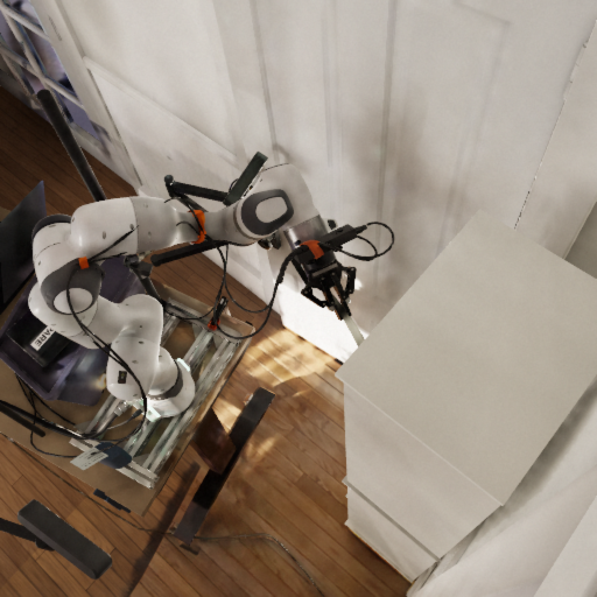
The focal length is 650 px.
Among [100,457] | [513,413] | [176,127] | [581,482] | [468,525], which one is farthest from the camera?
[176,127]

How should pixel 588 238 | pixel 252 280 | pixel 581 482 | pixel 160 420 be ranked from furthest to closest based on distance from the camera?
pixel 252 280 → pixel 160 420 → pixel 588 238 → pixel 581 482

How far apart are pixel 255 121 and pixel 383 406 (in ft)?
3.134

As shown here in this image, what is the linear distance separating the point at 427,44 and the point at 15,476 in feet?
7.487

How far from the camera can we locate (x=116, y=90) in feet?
7.754

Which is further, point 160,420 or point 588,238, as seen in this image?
point 160,420

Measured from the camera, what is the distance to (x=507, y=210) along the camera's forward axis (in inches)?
52.09

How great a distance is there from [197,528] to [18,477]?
78.4cm

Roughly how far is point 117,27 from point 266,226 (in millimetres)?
1087

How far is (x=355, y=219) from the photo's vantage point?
1.729m

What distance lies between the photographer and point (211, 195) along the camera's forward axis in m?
1.755

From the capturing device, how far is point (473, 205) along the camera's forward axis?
137.8 centimetres

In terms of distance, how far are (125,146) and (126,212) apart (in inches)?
66.91

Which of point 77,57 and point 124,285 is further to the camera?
point 77,57

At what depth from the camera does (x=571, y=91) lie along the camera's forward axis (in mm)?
983

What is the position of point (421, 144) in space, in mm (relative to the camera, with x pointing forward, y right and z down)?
(1335, 254, -319)

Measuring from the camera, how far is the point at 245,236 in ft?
4.435

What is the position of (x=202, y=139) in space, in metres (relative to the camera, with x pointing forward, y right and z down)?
(2.118, -0.315, -0.520)

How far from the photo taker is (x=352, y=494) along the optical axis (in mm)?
1782

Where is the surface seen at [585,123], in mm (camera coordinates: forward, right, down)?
(1010, 448, -274)

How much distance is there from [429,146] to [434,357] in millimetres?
529

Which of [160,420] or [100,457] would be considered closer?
[100,457]

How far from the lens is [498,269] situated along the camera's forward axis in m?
1.047
